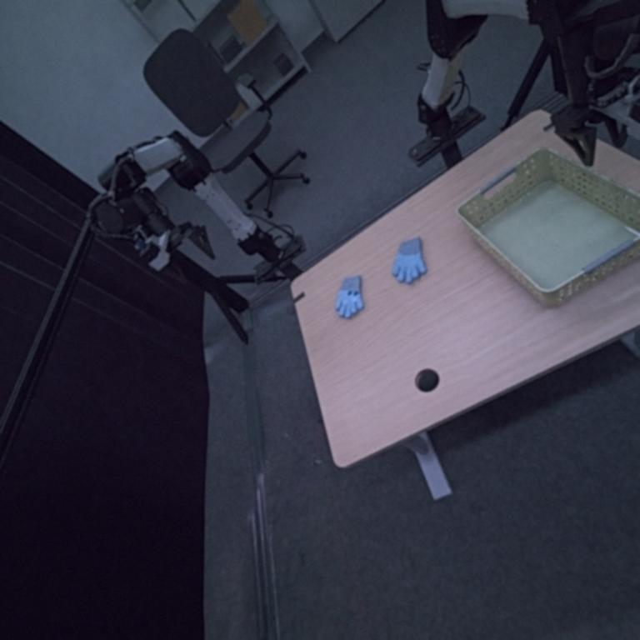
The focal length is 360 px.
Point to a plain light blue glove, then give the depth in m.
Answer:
(406, 257), 0.886 m

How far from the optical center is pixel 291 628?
1238 mm

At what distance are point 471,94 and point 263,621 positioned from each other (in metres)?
2.708

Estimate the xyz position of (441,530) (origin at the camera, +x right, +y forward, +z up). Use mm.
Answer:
(380, 1124, -659)

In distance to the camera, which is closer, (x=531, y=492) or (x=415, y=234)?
(x=415, y=234)

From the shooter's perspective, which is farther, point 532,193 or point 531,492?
point 531,492

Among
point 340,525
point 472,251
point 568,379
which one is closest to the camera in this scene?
point 472,251

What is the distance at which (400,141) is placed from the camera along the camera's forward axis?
2236mm

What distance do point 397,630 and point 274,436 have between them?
0.850 metres

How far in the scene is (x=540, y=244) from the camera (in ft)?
2.355

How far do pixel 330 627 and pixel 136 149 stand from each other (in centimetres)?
150.5

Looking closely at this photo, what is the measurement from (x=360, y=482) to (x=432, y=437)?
0.321 metres

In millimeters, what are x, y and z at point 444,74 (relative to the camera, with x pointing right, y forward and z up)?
(271, 781, 534)

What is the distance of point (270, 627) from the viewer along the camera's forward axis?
49.18 inches

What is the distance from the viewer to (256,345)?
6.838 ft

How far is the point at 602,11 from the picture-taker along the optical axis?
438 millimetres

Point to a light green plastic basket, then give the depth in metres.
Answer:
[564, 230], 0.703 metres

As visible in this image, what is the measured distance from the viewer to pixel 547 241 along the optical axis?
2.340 feet

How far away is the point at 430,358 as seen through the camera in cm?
73.9
